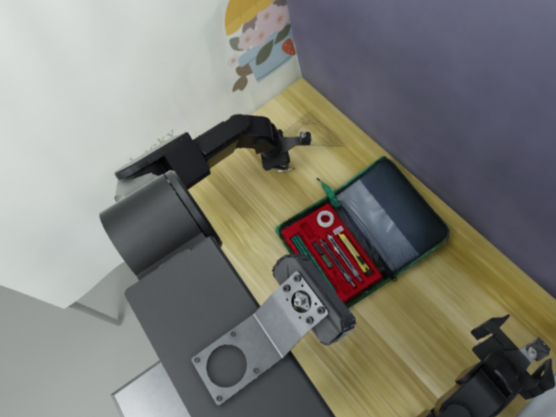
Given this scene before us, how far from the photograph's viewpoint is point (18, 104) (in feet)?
2.585

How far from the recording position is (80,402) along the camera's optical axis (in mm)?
1731

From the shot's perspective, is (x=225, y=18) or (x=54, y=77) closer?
(x=54, y=77)

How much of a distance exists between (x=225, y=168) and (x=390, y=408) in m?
0.753

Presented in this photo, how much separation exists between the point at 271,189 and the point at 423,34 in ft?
1.945

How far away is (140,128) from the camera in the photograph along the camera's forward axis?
1.043m

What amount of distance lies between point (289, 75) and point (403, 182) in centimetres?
48.2

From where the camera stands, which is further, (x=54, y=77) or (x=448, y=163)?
(x=448, y=163)

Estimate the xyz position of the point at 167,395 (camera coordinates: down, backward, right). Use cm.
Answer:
(22.8, -53.3, -13.5)

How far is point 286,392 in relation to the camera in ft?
1.363

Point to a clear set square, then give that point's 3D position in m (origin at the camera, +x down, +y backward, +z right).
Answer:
(329, 141), at (-0.195, -1.263, 0.152)

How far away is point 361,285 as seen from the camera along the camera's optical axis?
1.069 meters

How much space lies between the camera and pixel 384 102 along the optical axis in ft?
3.396

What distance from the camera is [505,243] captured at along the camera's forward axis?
1.038 meters

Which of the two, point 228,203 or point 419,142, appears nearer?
point 419,142

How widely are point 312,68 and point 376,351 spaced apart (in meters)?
0.789

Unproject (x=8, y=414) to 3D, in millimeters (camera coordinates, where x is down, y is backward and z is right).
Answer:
(811, -1735, -1057)

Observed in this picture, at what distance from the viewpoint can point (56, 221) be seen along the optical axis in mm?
1085
